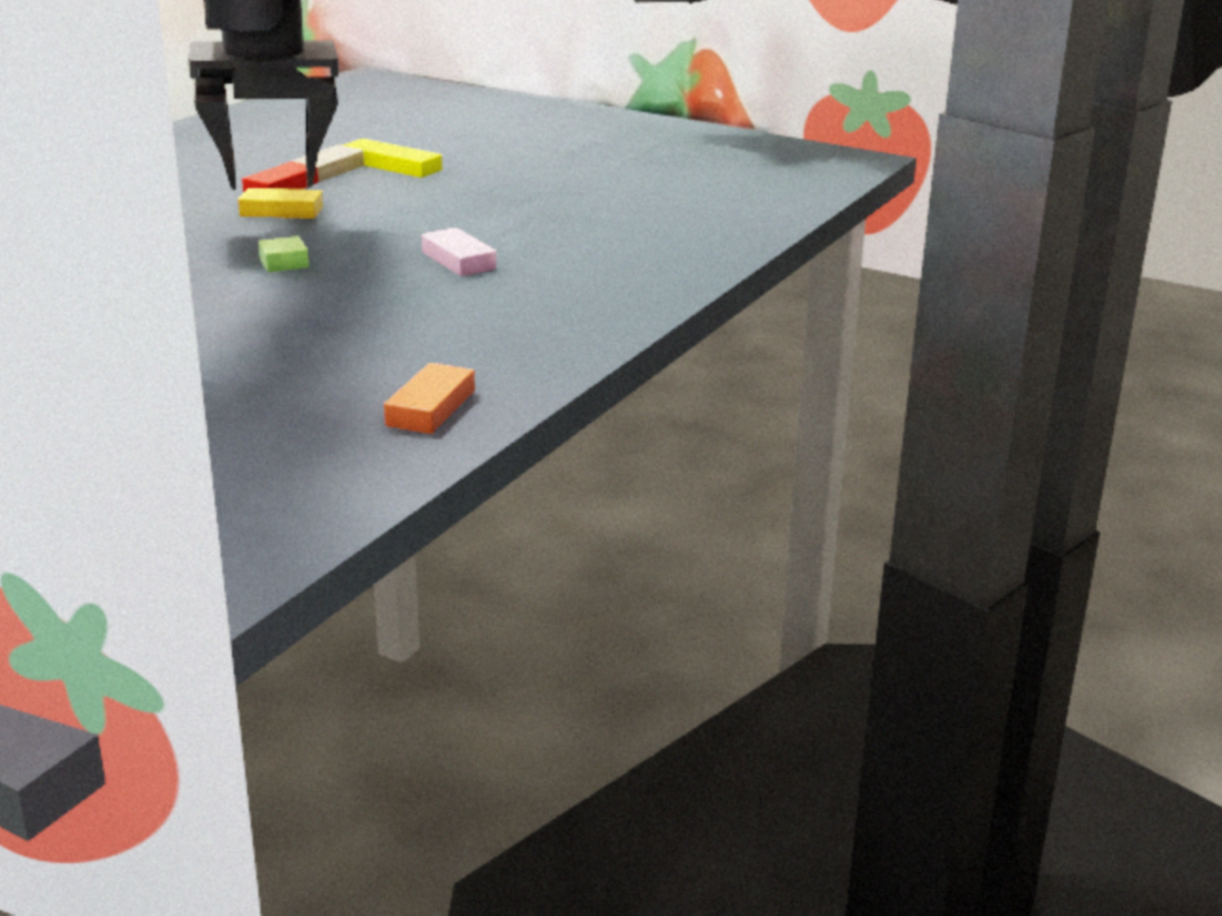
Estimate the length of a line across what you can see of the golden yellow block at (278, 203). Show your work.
Physical size ≈ 6.7 cm
Opposite edges: (237, 203), (323, 203)
Size in the image = 323 − 237 = 86 px
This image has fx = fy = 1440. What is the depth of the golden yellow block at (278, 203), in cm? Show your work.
Distance from the camera = focal length × physical size / size in the image = 1440 × 6.7 / 86 = 112.2 cm
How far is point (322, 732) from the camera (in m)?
1.721
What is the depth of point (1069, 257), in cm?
84.7
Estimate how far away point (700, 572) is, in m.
2.062
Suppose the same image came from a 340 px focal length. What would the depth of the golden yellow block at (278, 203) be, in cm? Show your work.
Distance from the camera = focal length × physical size / size in the image = 340 × 6.7 / 86 = 26.5 cm
